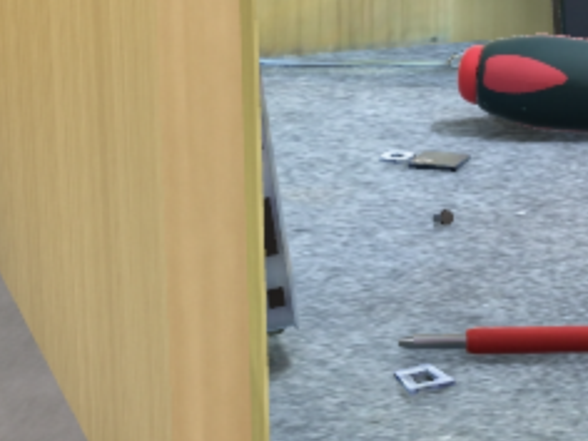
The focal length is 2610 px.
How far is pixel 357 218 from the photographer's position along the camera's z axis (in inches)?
29.34

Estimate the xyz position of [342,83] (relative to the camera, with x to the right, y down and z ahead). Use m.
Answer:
(0.017, -0.047, 0.905)

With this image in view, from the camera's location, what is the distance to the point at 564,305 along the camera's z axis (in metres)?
0.665

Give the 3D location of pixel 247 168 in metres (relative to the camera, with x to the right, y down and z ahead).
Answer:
(-0.008, -0.010, 0.480)

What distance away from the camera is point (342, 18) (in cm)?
95.0

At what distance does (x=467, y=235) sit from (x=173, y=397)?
259 mm

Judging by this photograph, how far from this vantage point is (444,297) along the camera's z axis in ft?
2.209

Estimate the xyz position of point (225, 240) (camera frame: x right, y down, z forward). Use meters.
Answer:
(-0.012, 0.004, 0.473)

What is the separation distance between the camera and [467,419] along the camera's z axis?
588 mm

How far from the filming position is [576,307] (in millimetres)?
663

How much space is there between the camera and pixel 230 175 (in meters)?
0.470

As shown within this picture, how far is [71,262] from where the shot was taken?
22.83 inches

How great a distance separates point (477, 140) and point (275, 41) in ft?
0.466

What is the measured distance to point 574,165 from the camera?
0.795 metres
